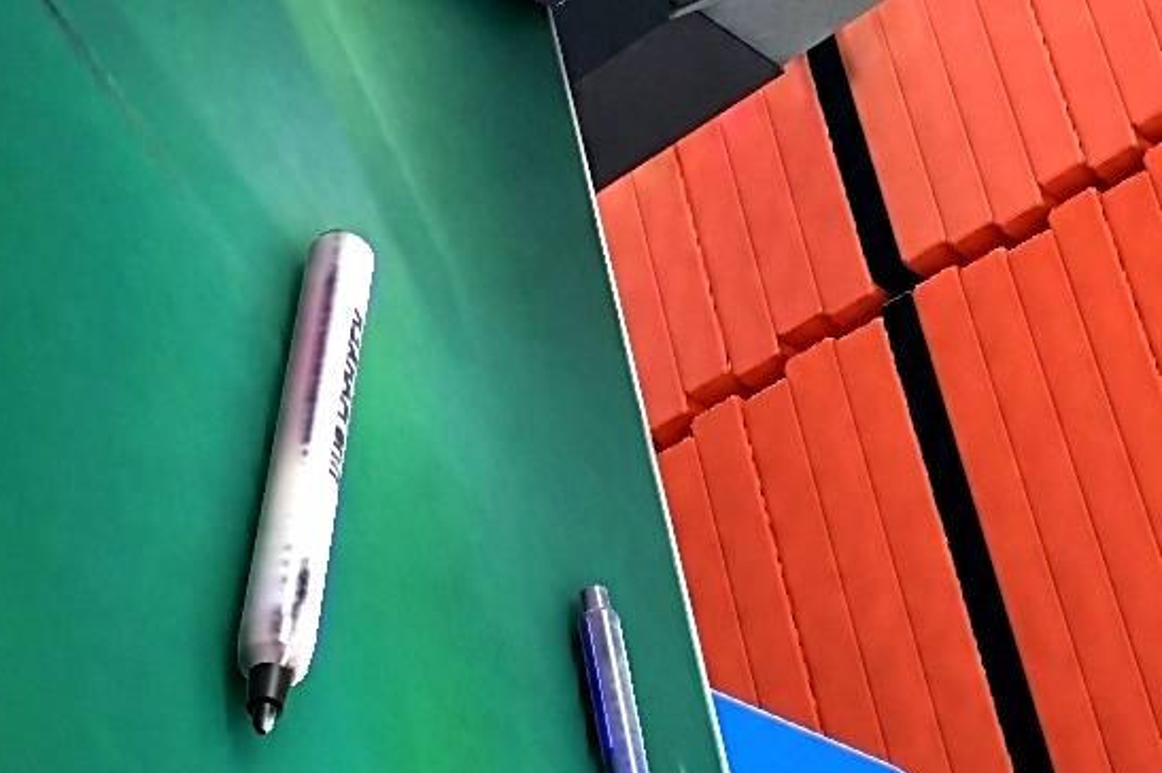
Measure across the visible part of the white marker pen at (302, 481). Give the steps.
True size ~ 1.6 cm
Edges: (268, 475), (337, 488)
Size in the image = sqrt((337 - 268)**2 + (488 - 475)**2) = 70 px
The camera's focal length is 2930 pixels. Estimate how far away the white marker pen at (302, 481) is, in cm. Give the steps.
Distance from the camera = focal length * true size / size in the image = 2930 * 1.6 / 70 = 67.0 cm
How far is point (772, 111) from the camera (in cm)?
231.0
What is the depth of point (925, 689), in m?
2.043
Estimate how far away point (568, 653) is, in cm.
73.7
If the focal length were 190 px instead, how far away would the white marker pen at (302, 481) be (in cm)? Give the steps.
Distance from the camera = focal length * true size / size in the image = 190 * 1.6 / 70 = 4.3 cm
